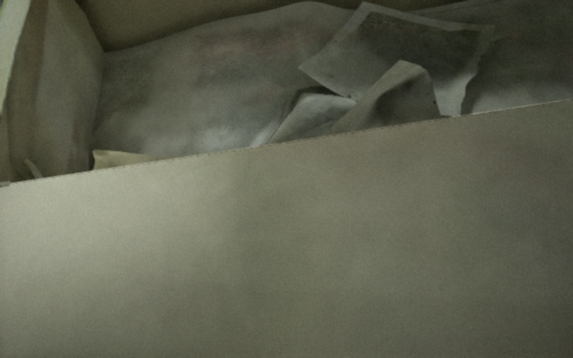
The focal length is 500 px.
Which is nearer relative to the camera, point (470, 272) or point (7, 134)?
point (470, 272)

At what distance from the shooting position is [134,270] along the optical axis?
0.349 feet

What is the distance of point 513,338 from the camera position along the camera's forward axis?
0.262 ft

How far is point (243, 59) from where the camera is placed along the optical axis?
228mm

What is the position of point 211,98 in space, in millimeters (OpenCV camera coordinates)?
(-32, -34, 213)

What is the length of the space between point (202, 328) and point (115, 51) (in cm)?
20.9

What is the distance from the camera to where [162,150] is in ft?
0.67

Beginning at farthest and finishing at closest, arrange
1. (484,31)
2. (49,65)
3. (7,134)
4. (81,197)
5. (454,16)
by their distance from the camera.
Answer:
1. (454,16)
2. (484,31)
3. (49,65)
4. (7,134)
5. (81,197)

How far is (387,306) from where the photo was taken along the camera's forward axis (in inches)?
3.50

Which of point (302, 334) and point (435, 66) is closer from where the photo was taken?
point (302, 334)

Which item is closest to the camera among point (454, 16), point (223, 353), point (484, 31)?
point (223, 353)

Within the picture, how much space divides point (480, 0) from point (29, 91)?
212 mm

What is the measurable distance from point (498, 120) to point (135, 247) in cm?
9.2

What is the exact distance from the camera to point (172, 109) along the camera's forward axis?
216 millimetres

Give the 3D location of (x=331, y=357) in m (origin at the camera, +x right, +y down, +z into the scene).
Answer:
(0.008, 0.030, 0.083)

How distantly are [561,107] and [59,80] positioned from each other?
7.30 inches

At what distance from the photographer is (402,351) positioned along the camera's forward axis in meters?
0.08

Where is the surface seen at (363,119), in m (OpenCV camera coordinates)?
(0.027, -0.021, 0.174)

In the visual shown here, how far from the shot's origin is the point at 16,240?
0.396 feet

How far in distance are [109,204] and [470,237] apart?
0.276 feet

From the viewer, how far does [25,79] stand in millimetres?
188

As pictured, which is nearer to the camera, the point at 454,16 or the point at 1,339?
the point at 1,339

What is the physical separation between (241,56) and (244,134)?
4.7 centimetres
